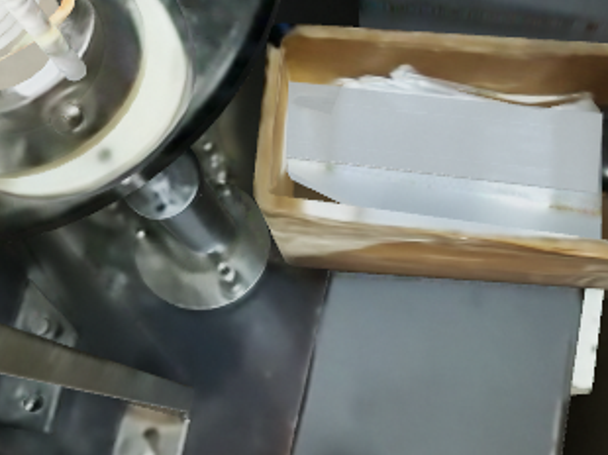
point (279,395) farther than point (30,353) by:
0.212 m
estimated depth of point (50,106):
0.266 m
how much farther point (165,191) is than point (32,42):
0.183 m
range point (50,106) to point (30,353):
0.080 m
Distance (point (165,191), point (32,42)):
0.186 m
